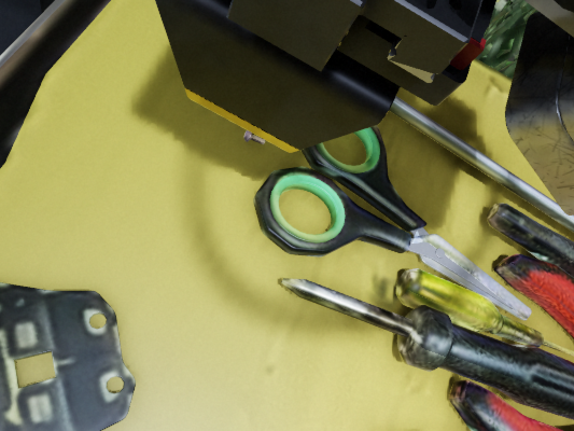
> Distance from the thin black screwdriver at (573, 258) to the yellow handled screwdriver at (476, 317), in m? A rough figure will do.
0.06 m
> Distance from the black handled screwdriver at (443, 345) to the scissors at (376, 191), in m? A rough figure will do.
0.07 m
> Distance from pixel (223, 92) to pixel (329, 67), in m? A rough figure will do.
0.03 m
